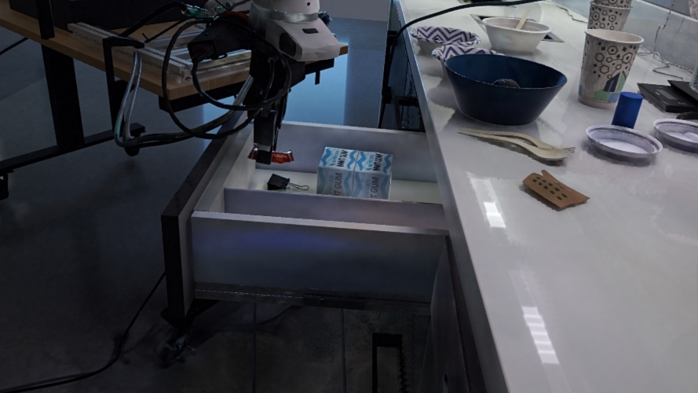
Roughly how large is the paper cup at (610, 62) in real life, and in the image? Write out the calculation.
Real size ≈ 13.4 cm
Opposite edges: (606, 109), (614, 30)
Size in the image = sqrt((614 - 606)^2 + (109 - 30)^2) = 79 px
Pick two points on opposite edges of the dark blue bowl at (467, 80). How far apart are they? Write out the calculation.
Real size ≈ 14.4 cm
Opposite edges: (449, 83), (554, 97)
Size in the image = sqrt((554 - 449)^2 + (97 - 83)^2) = 106 px
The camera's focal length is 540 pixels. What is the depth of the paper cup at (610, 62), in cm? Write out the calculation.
Depth = focal length * real size / size in the image = 540 * 13.4 / 79 = 91.6 cm
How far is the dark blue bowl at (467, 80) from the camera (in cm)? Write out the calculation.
Depth = focal length * real size / size in the image = 540 * 14.4 / 106 = 73.4 cm
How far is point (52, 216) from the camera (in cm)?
197.0
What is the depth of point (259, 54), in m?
0.700
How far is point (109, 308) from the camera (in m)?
1.568
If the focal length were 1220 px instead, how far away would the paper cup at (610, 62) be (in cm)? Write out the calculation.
Depth = focal length * real size / size in the image = 1220 * 13.4 / 79 = 206.9 cm
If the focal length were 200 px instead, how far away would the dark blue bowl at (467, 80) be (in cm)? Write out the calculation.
Depth = focal length * real size / size in the image = 200 * 14.4 / 106 = 27.2 cm
